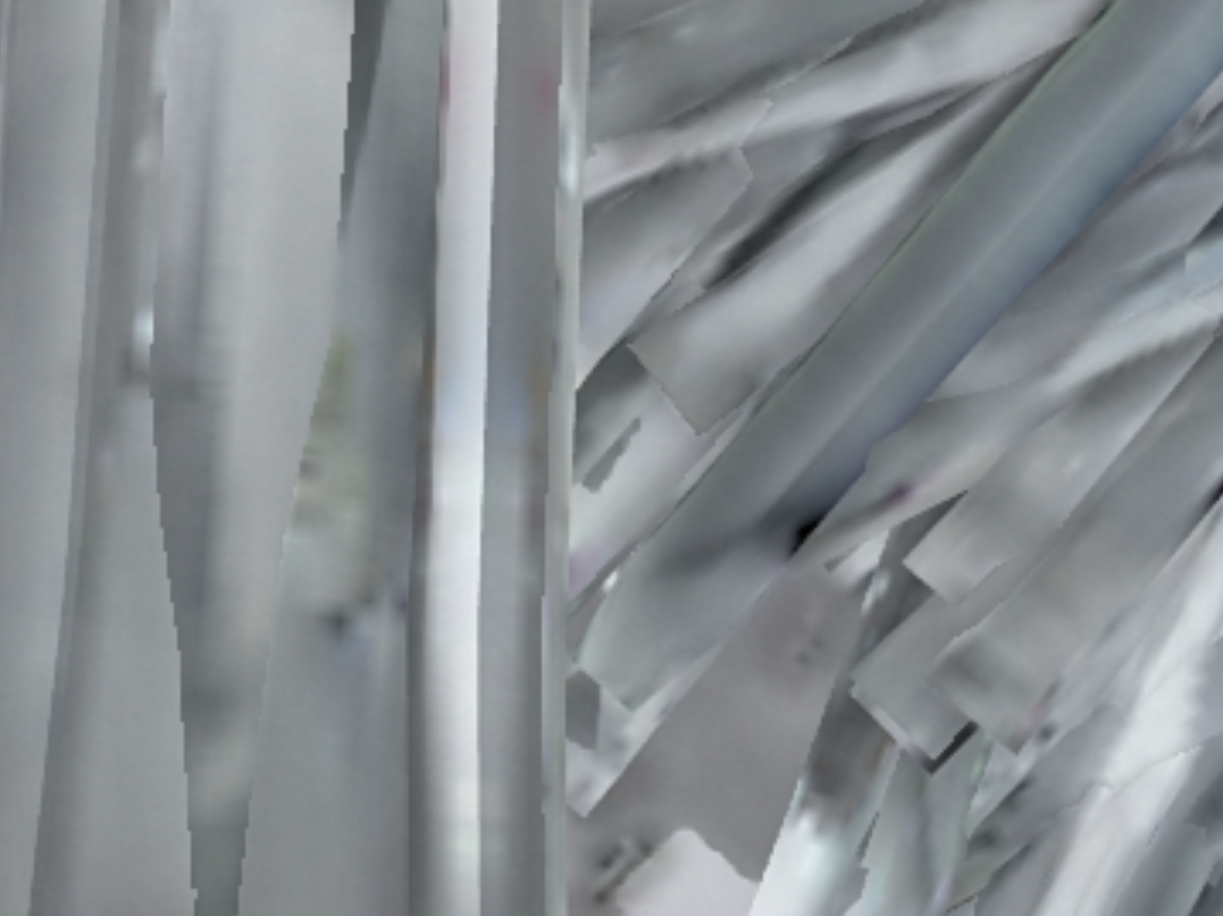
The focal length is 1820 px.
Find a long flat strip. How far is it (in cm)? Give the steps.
Location: (1108, 69)
Endpoints: (1000, 126), (1096, 207)
Size in the image = sqrt((1096 - 1000)^2 + (207 - 126)^2) = 126 px
Actual size: about 2.5 cm
Depth = focal length * actual size / size in the image = 1820 * 2.5 / 126 = 36.1 cm
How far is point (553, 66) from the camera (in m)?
0.149
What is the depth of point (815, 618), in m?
0.406
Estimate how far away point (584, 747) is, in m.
0.388
